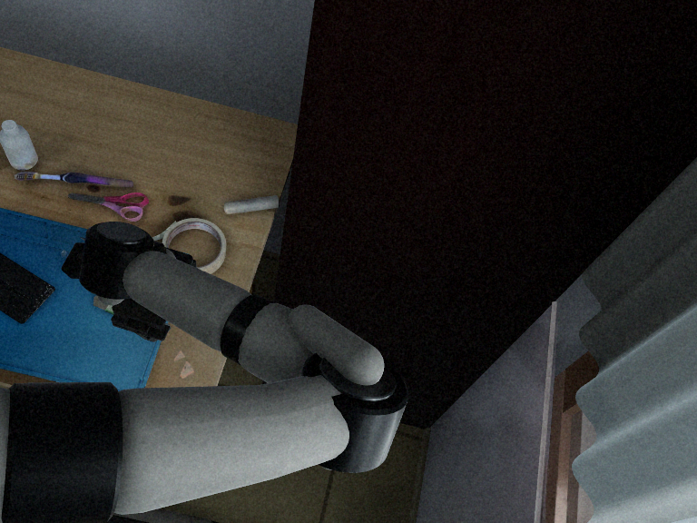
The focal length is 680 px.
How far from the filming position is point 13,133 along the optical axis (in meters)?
1.057

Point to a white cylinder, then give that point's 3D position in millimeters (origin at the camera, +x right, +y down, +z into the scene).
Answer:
[241,205], at (-178, -93, 1136)

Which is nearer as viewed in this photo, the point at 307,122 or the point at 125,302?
the point at 125,302

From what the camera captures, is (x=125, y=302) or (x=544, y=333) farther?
(x=544, y=333)

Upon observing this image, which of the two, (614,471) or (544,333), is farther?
(544,333)

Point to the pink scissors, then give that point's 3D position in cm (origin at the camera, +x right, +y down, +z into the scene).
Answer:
[110,200], at (-38.9, -10.0, 111.3)

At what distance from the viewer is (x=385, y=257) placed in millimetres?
1151

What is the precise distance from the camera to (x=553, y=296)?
1.141 m

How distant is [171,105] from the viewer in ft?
4.050

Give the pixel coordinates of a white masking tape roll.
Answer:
(217, 231)

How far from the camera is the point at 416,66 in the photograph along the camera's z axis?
0.777 meters

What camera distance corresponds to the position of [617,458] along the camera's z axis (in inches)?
28.63

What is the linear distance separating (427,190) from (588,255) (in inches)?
10.53

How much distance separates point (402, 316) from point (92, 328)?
57.8cm

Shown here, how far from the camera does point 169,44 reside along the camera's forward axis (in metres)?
1.419

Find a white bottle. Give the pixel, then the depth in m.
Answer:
(20, 147), 1.074 m

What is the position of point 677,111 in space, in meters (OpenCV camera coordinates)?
(0.362, -0.165, 0.750)

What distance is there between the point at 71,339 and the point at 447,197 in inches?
23.14

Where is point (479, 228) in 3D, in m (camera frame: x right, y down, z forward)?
(0.196, -0.050, 1.020)

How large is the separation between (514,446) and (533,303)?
24.5 centimetres

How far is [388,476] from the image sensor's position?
5.969 ft
